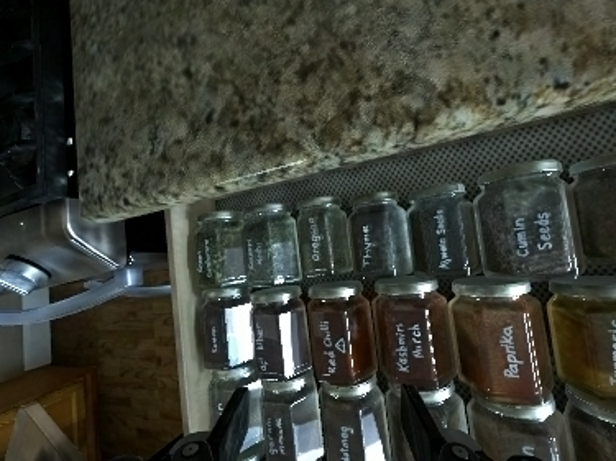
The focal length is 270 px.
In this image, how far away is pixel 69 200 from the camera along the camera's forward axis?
0.312 metres

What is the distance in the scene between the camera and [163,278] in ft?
5.219

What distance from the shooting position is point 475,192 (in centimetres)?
28.0

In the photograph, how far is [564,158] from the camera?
0.813 feet

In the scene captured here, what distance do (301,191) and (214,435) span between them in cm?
30.1

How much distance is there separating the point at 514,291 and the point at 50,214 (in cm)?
47.9

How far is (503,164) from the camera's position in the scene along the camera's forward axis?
0.270 meters

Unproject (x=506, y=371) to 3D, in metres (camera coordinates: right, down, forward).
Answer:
(0.167, 0.117, 0.209)

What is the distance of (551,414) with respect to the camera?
0.205 meters

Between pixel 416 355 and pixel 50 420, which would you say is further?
pixel 50 420

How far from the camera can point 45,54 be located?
0.318m

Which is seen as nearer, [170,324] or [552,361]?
[552,361]

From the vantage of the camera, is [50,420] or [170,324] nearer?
[50,420]

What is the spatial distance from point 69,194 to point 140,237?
8.8 cm

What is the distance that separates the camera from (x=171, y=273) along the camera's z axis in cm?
35.6

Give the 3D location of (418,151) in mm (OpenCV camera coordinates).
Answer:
(132, -93, 304)

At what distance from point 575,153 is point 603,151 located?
0.069 feet

